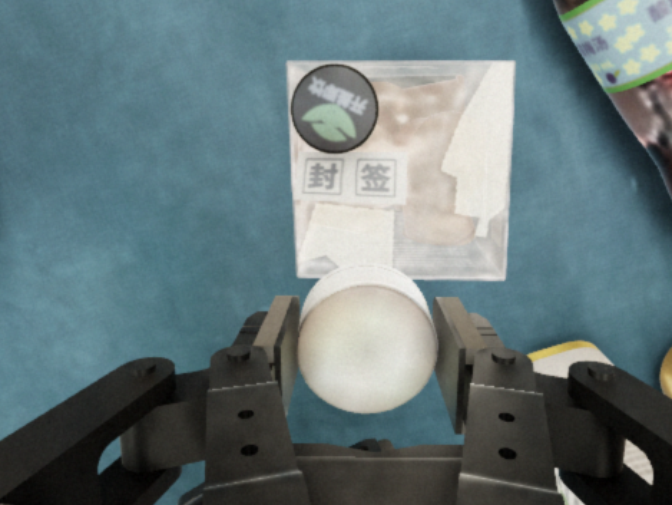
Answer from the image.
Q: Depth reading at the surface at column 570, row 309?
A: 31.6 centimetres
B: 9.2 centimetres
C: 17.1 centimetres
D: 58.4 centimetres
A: A
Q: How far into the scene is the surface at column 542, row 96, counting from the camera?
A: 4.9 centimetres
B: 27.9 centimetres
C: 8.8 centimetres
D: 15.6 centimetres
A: B
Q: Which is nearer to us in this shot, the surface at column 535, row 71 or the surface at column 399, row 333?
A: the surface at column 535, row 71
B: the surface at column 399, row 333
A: B
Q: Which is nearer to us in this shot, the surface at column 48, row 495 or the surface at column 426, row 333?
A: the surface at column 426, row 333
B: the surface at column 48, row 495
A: B
